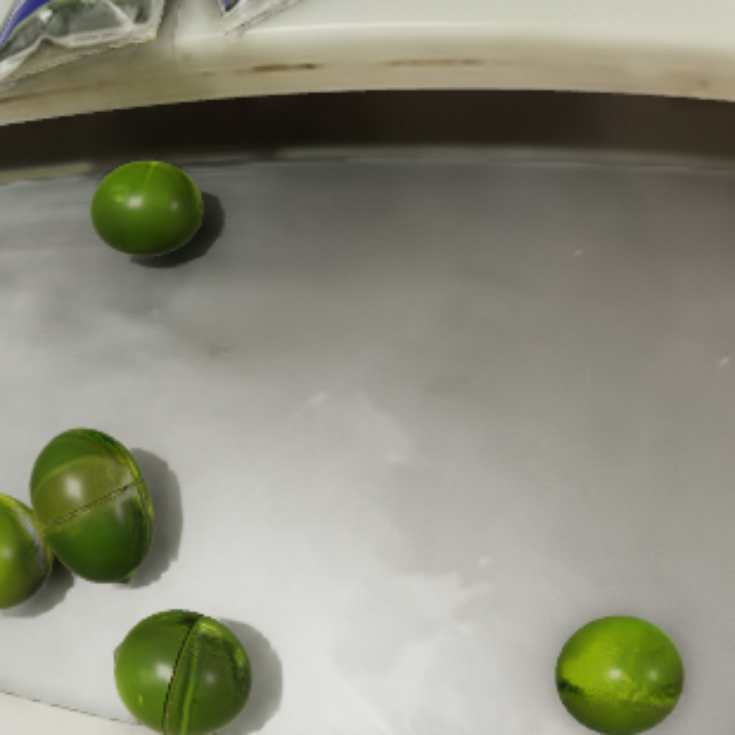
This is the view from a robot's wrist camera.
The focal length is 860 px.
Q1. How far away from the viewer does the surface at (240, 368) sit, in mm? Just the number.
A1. 393

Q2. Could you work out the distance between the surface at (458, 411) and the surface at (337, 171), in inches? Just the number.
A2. 5.7

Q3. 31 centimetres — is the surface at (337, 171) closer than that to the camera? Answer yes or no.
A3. No

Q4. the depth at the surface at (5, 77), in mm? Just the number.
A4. 357

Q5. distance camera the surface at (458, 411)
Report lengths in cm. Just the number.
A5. 36.5

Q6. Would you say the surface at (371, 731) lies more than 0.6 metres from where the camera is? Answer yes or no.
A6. No

